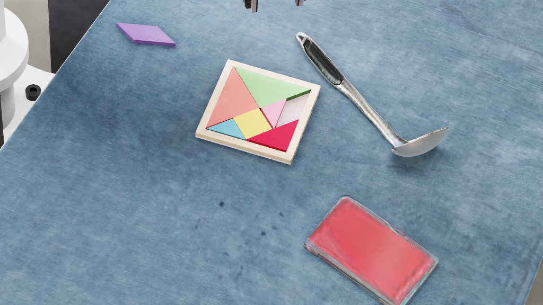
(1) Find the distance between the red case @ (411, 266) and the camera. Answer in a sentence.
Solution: It's 2.01 m away.
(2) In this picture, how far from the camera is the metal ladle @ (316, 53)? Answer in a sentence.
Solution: It's 2.19 m away.
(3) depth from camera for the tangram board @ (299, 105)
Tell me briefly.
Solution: Estimated at 2.14 m.
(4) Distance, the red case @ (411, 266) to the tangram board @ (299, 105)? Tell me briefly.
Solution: 0.26 m
